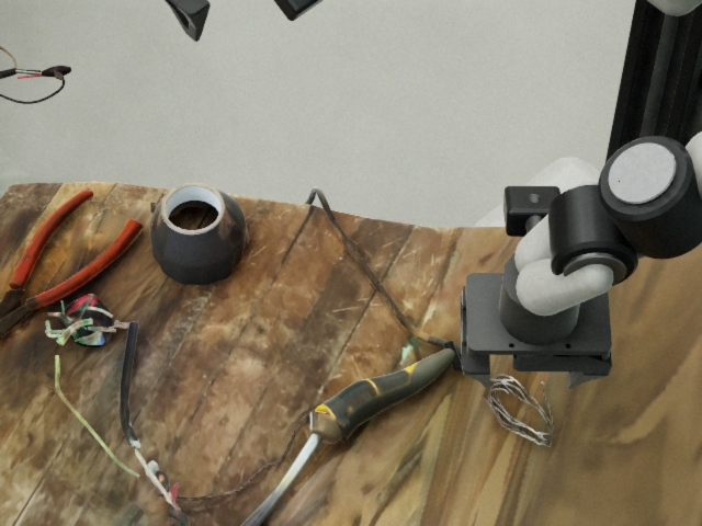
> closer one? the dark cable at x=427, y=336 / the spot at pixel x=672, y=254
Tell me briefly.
The spot at pixel x=672, y=254, by the look of it.
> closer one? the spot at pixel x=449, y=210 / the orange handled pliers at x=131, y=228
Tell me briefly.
The orange handled pliers at x=131, y=228, by the look of it.
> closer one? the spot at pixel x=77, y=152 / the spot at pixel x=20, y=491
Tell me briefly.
The spot at pixel x=20, y=491, by the look of it.
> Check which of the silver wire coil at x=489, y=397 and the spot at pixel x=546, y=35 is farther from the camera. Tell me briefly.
The spot at pixel x=546, y=35 lies farther out.
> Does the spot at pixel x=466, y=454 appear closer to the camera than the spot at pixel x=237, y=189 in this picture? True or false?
true
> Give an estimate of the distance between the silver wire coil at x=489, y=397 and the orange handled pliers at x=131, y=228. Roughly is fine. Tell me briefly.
1 foot
